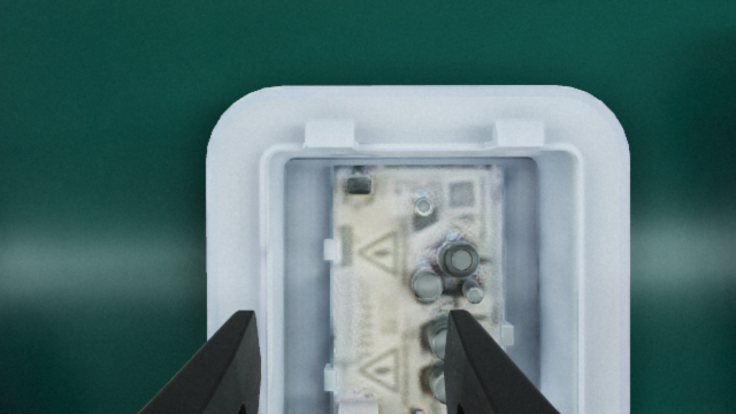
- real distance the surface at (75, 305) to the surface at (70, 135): 1.9 inches
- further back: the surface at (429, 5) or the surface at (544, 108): the surface at (429, 5)
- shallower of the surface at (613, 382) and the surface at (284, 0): the surface at (613, 382)
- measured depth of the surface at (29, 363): 7.3 inches
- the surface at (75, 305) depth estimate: 7.4 inches
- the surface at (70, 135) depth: 7.4 inches
